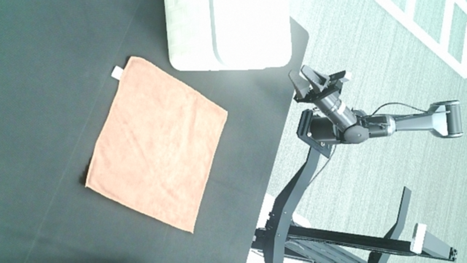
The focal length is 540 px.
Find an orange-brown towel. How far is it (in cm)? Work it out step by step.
Pixel: (147, 132)
Edges: (135, 210), (174, 78)
Apparent span = √((174 − 135)² + (210 − 78)²) = 138 px
True span ≈ 34.2 cm
Distance from the camera = focal length × true span / apparent span = 540 × 34.2 / 138 = 133.8 cm
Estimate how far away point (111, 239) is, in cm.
123.6
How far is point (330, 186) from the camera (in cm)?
298.5
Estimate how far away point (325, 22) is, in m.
3.00
